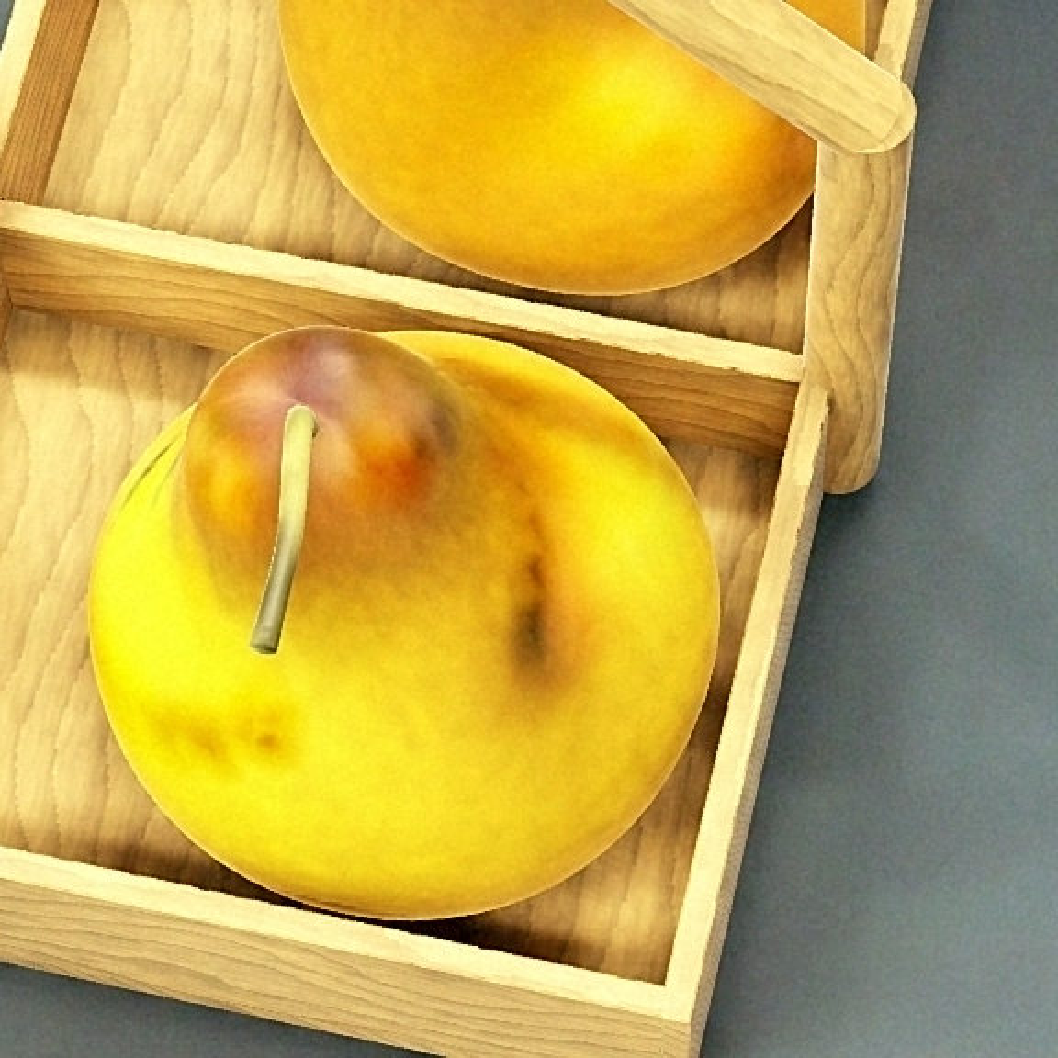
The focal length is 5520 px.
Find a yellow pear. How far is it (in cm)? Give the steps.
Position in the image: (384, 641)
Edge pixels: (95, 546), (704, 698)
Size in the image = √((704 - 95)² + (698 - 546)²) = 628 px
Physical size ≈ 7.8 cm
Depth = focal length · physical size / size in the image = 5520 · 7.8 / 628 = 68.6 cm
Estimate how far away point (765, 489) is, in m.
0.730
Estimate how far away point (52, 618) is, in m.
0.729
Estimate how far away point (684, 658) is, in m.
0.676
